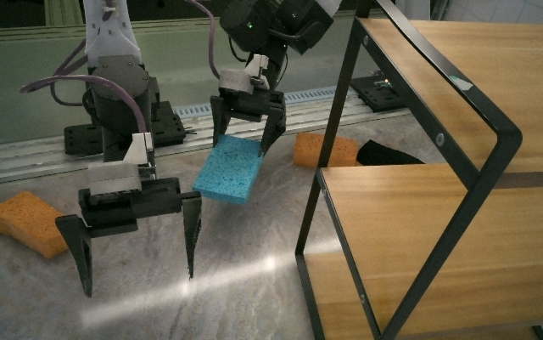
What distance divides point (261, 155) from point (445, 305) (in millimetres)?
340

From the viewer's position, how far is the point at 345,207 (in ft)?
1.38

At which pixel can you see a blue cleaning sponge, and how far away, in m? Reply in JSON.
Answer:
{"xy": [238, 155], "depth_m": 0.608}

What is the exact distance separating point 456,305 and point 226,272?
301 millimetres

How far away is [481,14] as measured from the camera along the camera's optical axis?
3.532 feet

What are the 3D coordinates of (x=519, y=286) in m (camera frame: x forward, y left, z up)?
(0.367, -0.222, -0.104)

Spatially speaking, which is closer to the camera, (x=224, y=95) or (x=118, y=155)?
(x=118, y=155)

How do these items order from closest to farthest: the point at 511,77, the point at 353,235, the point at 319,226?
1. the point at 511,77
2. the point at 353,235
3. the point at 319,226

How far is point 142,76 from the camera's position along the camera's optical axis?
423 millimetres

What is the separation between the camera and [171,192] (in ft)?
1.41

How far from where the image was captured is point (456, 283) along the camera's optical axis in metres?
0.36

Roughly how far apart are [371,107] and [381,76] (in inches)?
5.52

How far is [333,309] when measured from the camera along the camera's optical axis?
20.24 inches

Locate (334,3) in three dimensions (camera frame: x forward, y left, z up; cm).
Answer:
(64.7, -10.0, 26.1)

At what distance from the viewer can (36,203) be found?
571 millimetres

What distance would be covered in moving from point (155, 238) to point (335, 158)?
326mm

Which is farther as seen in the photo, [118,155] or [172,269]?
[172,269]

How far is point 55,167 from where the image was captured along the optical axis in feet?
2.21
